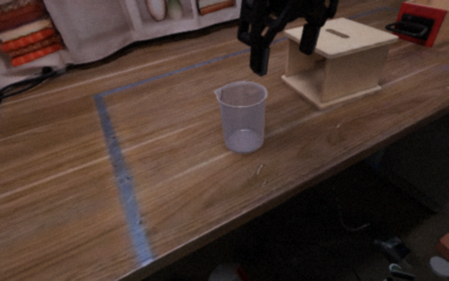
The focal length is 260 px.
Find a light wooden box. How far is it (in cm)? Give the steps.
Pixel: (355, 61)
Endpoints: (286, 48), (378, 79)
Size in pixels = sqrt((378 - 286)^2 + (79 - 48)^2) = 97 px
True size: about 19.2 cm
Depth = focal length * true size / size in pixels = 260 * 19.2 / 97 = 51.5 cm
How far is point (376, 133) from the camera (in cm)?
44.1
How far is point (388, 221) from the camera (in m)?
1.25
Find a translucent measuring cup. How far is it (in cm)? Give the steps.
Pixel: (249, 138)
Endpoints: (238, 81), (253, 151)
Size in pixels = sqrt((253 - 238)^2 + (151 - 81)^2) = 72 px
True size: about 11.5 cm
Depth = focal length * true size / size in pixels = 260 * 11.5 / 72 = 41.5 cm
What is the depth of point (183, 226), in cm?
33.4
